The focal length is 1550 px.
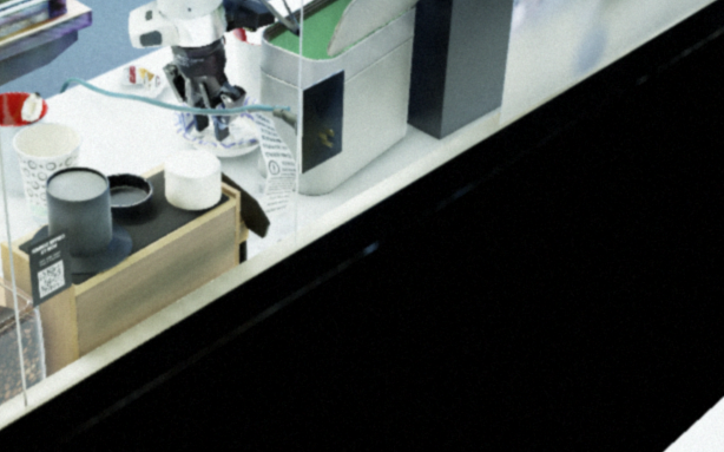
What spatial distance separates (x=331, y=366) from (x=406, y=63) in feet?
1.636

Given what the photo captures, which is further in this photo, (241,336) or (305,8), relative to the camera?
(305,8)

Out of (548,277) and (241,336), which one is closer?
(241,336)

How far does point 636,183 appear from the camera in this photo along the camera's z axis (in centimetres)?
238.3

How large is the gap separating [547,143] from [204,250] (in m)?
0.558

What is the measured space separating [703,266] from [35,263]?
5.026 feet

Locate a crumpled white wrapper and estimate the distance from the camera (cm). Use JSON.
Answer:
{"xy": [131, 73], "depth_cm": 234.7}

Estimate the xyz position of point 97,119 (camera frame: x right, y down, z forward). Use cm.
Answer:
(-38.8, -15.5, 227.4)

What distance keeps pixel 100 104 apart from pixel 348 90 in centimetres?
43.3

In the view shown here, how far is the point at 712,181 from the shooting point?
2.618m

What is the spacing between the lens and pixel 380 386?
203.6cm

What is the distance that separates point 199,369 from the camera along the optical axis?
1706mm

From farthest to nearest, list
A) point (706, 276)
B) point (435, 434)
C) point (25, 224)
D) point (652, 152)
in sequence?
point (706, 276) → point (652, 152) → point (435, 434) → point (25, 224)

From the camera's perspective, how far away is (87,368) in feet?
5.470

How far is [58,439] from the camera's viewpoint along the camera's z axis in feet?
5.193

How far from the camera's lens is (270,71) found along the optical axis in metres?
2.067

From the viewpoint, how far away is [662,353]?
109.58 inches

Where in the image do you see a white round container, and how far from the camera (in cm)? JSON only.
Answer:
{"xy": [201, 190], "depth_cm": 174.5}

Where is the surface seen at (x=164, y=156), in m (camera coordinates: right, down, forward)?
(-0.280, -0.099, 2.203)
